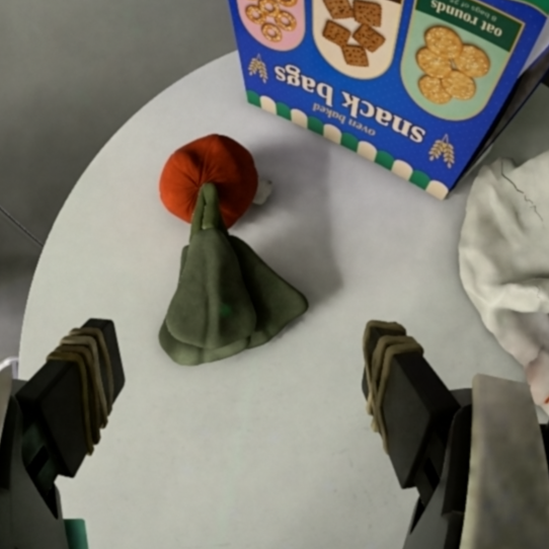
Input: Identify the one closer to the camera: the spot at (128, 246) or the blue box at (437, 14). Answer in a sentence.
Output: I'd say the blue box at (437, 14).
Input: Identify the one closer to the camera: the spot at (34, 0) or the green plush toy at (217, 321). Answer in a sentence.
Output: I'd say the green plush toy at (217, 321).
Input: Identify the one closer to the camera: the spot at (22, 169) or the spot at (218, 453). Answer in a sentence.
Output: I'd say the spot at (218, 453).
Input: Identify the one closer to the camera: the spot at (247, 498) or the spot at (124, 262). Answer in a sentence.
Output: I'd say the spot at (247, 498).
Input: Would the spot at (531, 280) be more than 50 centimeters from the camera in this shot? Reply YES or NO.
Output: NO.
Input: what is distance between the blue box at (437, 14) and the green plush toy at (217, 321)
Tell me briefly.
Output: About 23.8 centimeters apart.
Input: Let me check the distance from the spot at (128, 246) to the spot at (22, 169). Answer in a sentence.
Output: It comes to 52.5 centimeters.
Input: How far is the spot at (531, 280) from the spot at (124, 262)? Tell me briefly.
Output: Somewhere around 34.8 centimeters.
